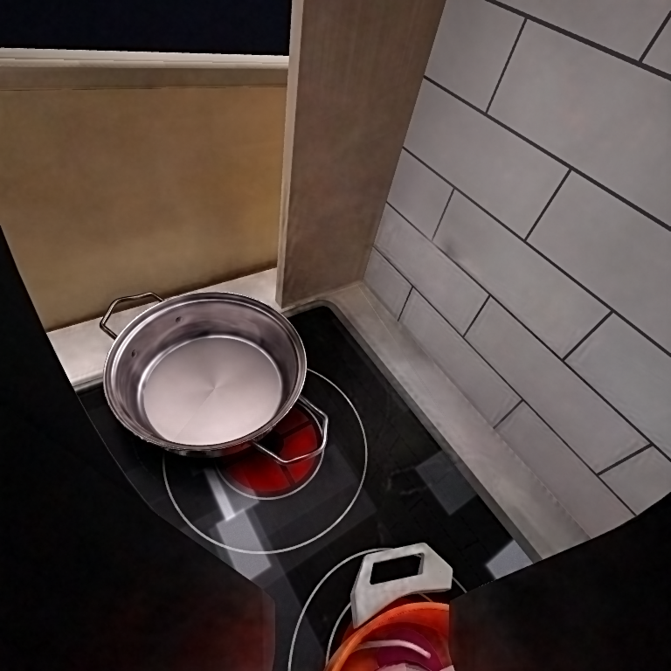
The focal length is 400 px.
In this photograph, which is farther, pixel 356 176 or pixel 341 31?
pixel 356 176

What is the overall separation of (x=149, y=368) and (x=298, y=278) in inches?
4.13

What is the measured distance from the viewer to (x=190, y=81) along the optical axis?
0.598 ft

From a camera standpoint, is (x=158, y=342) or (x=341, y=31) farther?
(x=158, y=342)

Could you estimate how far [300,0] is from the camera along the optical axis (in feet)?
0.50

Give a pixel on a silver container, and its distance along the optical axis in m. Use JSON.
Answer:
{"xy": [232, 348], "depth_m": 0.243}

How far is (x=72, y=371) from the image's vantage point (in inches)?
8.75

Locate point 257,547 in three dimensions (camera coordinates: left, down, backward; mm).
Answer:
(35, 95, -179)

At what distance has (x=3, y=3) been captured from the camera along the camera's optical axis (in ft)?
1.17

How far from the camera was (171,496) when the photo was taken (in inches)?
7.33

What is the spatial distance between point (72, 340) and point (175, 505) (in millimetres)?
122

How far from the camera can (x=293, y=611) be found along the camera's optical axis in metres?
0.17

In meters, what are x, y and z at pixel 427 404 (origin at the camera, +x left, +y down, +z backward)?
(-0.057, 0.043, -0.246)

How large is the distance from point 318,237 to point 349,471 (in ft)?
0.45

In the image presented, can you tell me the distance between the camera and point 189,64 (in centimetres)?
17.8

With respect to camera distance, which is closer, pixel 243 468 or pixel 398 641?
pixel 398 641

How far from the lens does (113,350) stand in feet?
0.65

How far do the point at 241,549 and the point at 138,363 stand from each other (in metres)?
0.11
